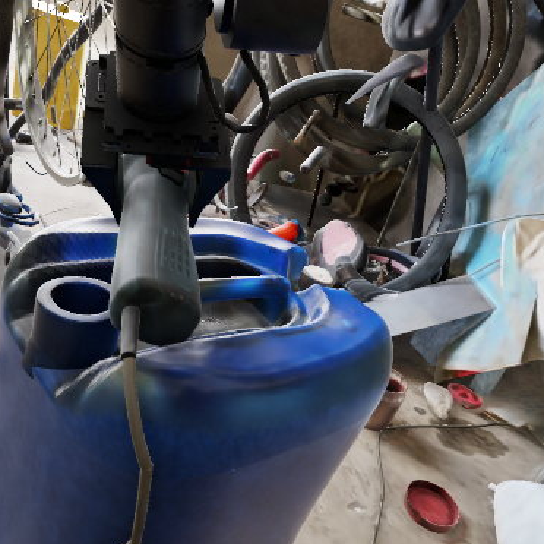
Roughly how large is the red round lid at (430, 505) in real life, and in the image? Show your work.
Actual span: about 10.1 cm
Endpoints: (408, 484), (452, 527)
Span in pixels = sqrt((452 - 408)^2 + (527 - 484)^2) = 62 px
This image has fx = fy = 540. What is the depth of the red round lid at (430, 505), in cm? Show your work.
Depth = focal length * actual span / span in pixels = 540 * 10.1 / 62 = 88.0 cm
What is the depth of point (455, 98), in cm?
169.3
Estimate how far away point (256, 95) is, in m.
2.093
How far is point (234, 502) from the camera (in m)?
0.394
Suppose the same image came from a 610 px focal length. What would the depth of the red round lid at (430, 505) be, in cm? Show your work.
Depth = focal length * actual span / span in pixels = 610 * 10.1 / 62 = 99.4 cm
